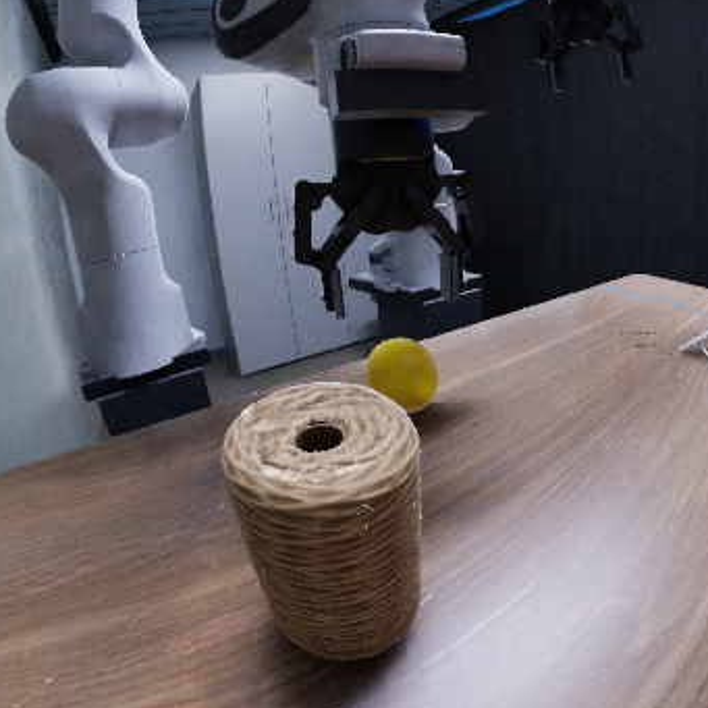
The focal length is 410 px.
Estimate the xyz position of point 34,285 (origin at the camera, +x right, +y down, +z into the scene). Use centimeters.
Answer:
(-139.1, -29.3, 139.4)

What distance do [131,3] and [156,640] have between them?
646 millimetres

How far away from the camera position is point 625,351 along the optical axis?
398 mm

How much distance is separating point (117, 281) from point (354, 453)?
42.0 centimetres

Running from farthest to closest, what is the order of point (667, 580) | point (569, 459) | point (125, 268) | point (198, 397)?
point (198, 397), point (125, 268), point (569, 459), point (667, 580)

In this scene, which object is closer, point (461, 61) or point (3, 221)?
point (461, 61)

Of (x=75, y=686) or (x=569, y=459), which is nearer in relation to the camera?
(x=75, y=686)

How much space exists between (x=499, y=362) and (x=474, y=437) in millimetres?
144

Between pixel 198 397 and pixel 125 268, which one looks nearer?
pixel 125 268

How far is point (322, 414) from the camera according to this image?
145 mm

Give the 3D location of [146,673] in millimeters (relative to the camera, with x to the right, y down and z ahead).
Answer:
(-99, 148, 133)

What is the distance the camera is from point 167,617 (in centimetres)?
16.6

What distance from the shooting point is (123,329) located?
0.43 metres

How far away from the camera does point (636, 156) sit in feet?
4.88

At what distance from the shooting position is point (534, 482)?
237mm

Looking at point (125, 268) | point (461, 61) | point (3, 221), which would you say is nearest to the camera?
point (461, 61)

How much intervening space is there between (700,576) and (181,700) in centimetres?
25.7

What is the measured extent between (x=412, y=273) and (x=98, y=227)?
480 millimetres

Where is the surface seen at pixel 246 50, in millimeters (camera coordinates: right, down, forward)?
(-86, -233, 250)

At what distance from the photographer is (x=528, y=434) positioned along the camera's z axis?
0.29 metres

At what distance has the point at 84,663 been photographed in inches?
5.18

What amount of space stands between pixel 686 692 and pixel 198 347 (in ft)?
1.80

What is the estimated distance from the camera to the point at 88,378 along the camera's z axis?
0.44 m
